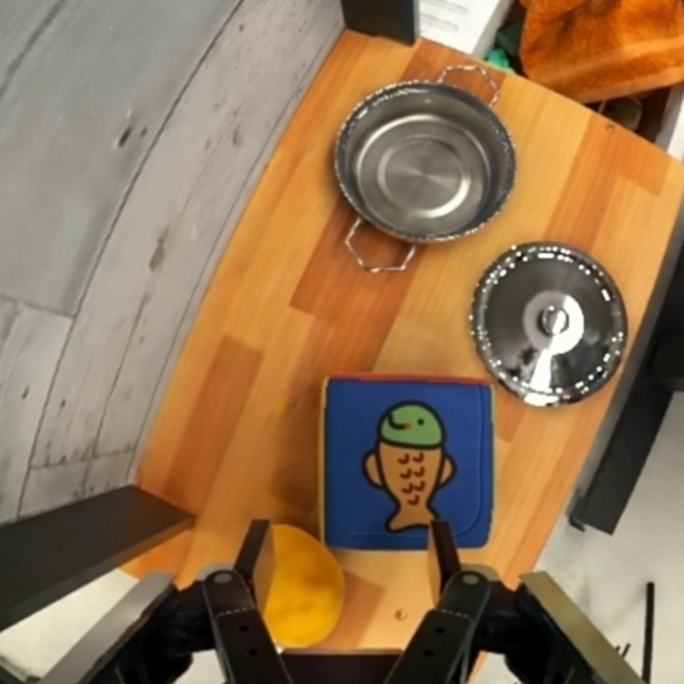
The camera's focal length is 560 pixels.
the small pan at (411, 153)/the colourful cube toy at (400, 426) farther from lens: The small pan.
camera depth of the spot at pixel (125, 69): 17 cm.
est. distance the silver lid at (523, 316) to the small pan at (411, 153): 12 cm.
